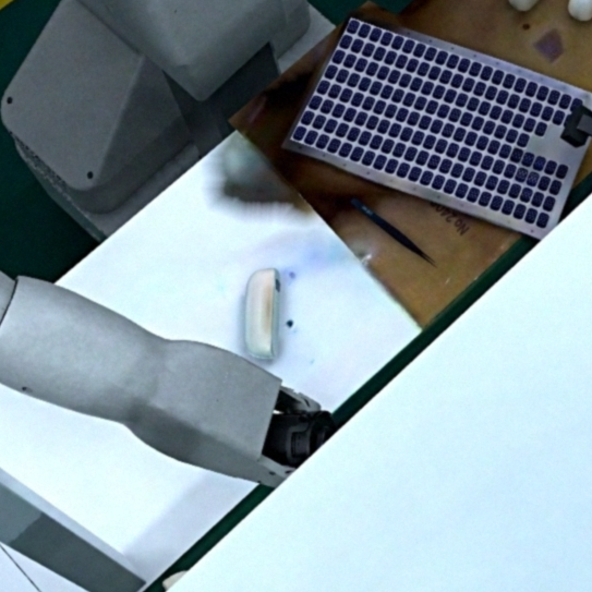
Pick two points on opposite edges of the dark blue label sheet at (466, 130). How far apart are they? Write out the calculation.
Physical size: about 35.3 cm
Endpoints: (316, 77), (577, 170)
Apparent size = sqrt((577 - 316)^2 + (170 - 77)^2) = 277 px
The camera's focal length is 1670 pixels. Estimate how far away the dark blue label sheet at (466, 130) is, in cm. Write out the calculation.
Depth = focal length * physical size / apparent size = 1670 * 35.3 / 277 = 212.8 cm
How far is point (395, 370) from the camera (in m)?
1.987
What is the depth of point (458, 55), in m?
2.133
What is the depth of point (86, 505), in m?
1.919
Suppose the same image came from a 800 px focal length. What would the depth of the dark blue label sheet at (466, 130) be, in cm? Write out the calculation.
Depth = focal length * physical size / apparent size = 800 * 35.3 / 277 = 101.9 cm
